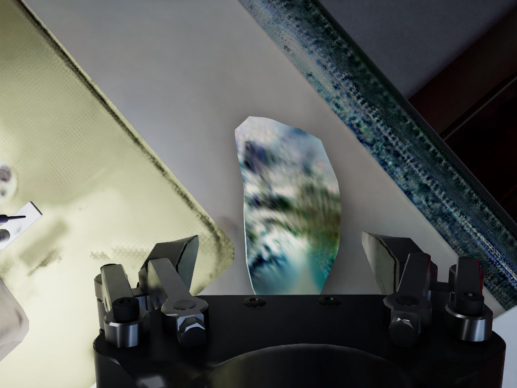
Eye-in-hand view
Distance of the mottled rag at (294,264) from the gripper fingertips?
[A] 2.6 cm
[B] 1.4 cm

A

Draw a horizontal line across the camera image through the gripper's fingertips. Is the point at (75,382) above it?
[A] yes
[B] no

B

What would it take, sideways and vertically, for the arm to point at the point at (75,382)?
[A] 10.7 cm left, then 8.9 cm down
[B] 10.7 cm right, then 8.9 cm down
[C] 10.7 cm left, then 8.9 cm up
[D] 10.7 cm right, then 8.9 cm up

A

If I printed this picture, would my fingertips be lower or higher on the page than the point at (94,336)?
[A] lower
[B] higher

B

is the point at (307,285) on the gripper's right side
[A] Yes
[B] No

A

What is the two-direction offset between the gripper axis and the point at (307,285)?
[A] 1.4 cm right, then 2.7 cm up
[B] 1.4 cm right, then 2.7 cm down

B

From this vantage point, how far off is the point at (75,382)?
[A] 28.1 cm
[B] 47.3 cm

A

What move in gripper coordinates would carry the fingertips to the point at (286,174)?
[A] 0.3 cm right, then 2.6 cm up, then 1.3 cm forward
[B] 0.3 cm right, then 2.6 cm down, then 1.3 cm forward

A

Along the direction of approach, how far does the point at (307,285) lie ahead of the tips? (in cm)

1.1 cm

